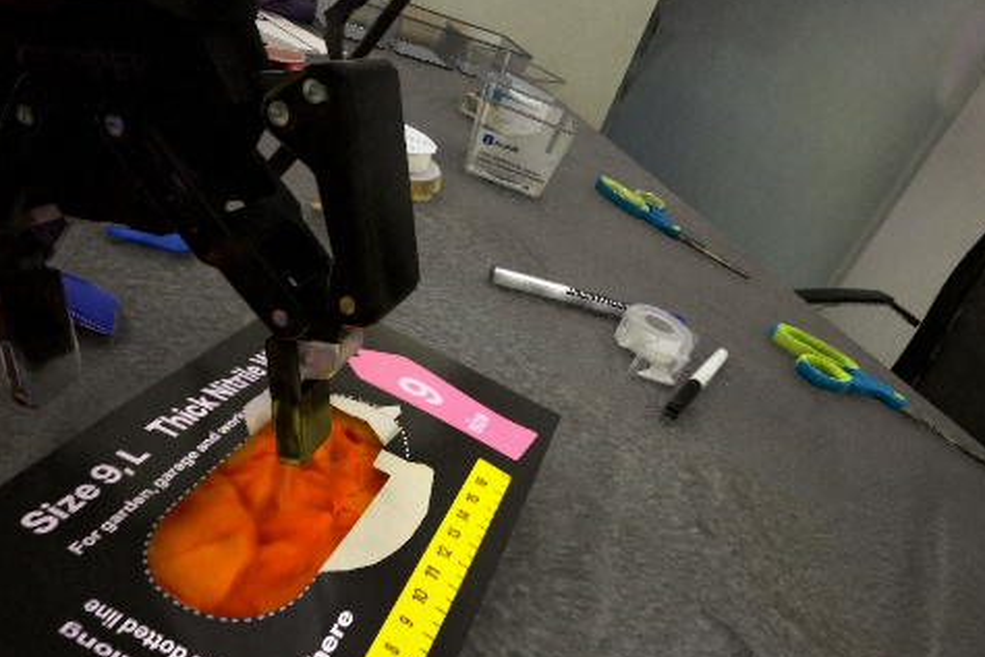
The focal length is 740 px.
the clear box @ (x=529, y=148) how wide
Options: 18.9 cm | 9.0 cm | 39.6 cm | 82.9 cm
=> 9.0 cm
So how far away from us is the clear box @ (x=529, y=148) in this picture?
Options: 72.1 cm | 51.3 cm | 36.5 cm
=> 72.1 cm
